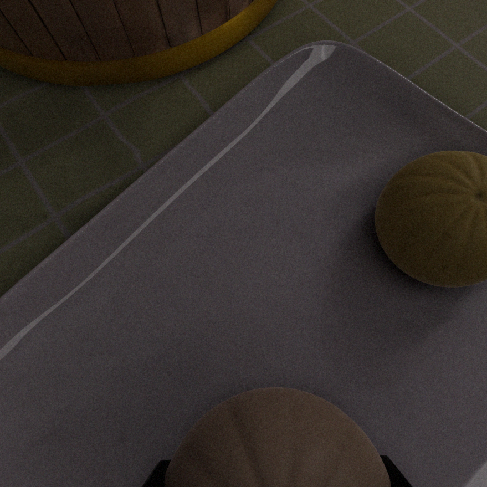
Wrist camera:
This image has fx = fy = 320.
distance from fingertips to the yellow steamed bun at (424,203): 10.0 cm
